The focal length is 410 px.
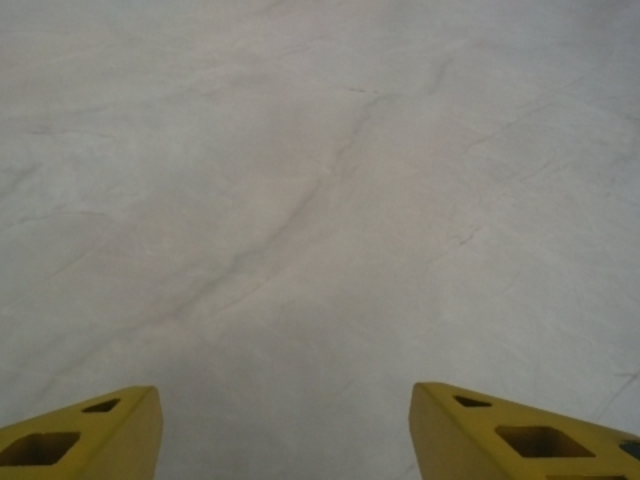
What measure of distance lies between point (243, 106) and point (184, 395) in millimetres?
165

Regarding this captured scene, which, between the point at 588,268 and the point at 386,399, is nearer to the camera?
the point at 386,399

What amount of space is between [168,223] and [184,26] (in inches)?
6.59

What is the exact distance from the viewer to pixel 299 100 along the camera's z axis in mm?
246

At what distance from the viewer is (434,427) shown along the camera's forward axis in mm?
80

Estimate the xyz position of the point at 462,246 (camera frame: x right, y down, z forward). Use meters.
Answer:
(0.066, 0.003, 0.199)

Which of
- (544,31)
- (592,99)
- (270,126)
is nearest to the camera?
(270,126)

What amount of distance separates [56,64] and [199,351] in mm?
222

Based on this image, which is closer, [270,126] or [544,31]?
[270,126]

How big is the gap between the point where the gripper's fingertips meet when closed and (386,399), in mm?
80

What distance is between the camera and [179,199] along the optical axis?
204mm

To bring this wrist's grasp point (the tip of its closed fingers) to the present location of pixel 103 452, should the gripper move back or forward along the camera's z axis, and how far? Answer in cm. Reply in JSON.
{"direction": "back", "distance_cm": 3.2}

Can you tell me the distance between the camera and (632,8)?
30.9 centimetres

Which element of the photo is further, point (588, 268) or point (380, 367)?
point (588, 268)

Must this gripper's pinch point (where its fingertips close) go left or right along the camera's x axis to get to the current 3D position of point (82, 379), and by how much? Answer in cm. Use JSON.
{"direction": "left", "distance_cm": 8.8}

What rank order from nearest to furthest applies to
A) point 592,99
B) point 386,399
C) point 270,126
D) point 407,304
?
point 386,399 < point 407,304 < point 270,126 < point 592,99

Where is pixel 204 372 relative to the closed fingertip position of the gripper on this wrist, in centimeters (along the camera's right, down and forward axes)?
(-3.9, 1.7, 6.9)

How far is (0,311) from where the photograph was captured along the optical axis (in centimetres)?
16.8

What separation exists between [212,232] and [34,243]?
0.285ft

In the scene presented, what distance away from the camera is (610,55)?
280 mm

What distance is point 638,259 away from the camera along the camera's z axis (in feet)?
0.66

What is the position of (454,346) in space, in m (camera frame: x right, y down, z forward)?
(0.054, 0.043, 0.174)

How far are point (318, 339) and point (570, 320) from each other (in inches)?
4.18

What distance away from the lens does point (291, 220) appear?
0.661 ft

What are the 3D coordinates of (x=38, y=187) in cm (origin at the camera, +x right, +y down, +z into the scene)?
(-14.9, -2.8, 20.3)

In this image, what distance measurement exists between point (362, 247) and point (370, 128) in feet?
0.26

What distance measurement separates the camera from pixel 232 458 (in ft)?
0.48
